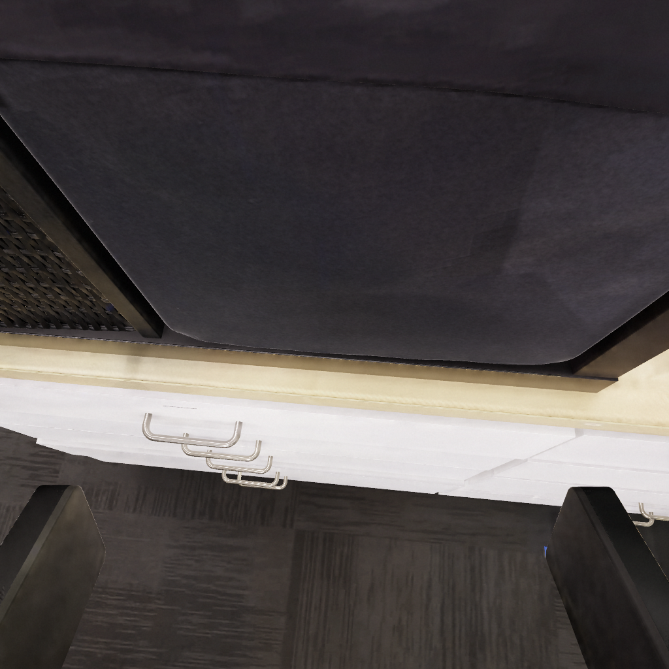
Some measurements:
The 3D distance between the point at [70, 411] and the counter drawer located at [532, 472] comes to 0.584 m.
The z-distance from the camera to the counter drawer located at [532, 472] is 0.664 m.
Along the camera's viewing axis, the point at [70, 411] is 0.583 m out.
